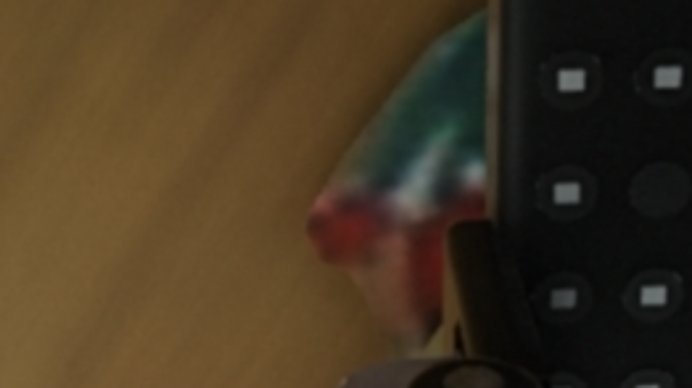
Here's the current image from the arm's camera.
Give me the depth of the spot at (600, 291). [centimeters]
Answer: Around 16.2 cm.
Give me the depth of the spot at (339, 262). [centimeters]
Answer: Around 20.9 cm.
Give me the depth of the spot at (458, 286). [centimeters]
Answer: Around 15.3 cm.
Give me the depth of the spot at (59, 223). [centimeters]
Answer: Around 20.8 cm.
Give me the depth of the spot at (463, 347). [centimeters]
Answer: Around 14.5 cm.
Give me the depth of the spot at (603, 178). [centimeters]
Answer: Around 15.7 cm.
